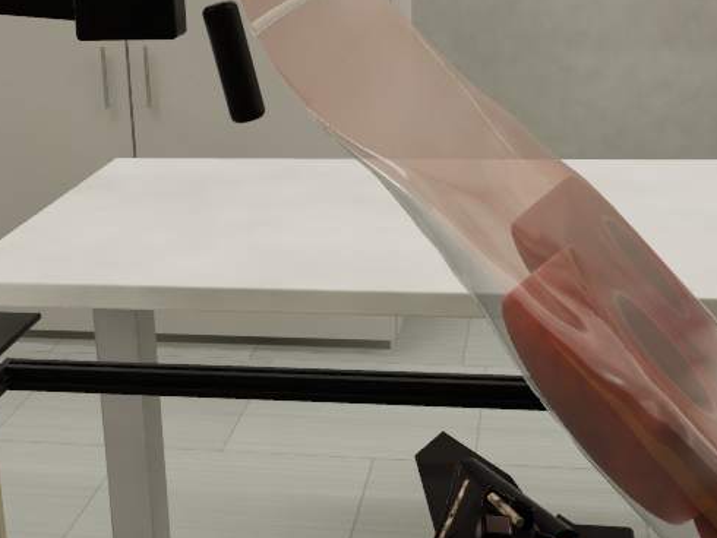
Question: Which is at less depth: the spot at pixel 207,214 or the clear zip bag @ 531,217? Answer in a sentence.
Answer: The clear zip bag @ 531,217 is nearer.

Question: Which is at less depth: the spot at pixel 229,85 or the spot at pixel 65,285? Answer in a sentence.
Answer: The spot at pixel 229,85 is nearer.

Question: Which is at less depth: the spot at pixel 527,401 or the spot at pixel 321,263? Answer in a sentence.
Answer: The spot at pixel 527,401 is nearer.

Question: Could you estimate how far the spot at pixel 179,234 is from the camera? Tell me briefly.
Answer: Estimated at 5.0 feet.

